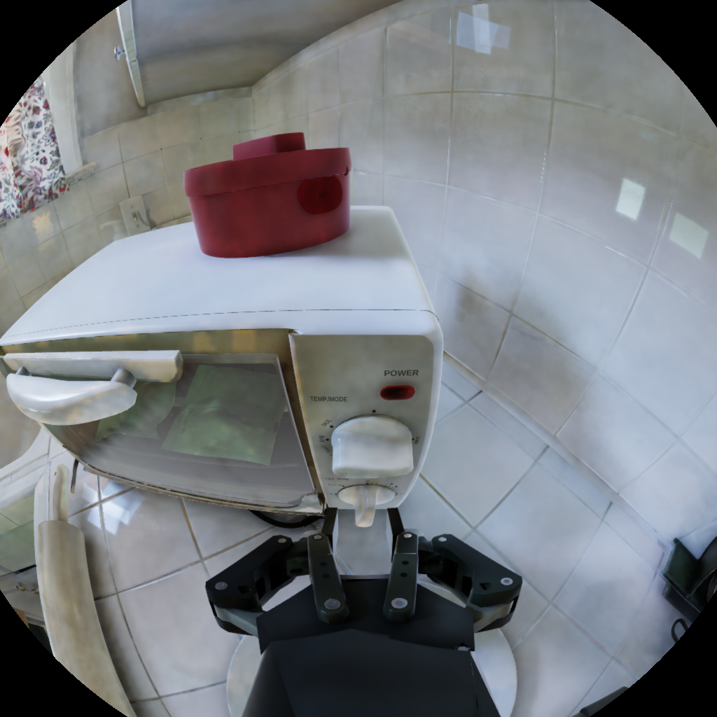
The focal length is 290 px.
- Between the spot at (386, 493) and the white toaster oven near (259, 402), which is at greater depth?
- The spot at (386, 493).
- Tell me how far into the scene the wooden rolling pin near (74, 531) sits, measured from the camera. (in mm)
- Approx. 158 mm.
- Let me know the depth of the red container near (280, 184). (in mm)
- Approx. 138 mm.
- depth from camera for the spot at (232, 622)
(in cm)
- Approx. 8.0 cm.
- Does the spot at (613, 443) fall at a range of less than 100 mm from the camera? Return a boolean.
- False
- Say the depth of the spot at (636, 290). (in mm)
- Approx. 157 mm.
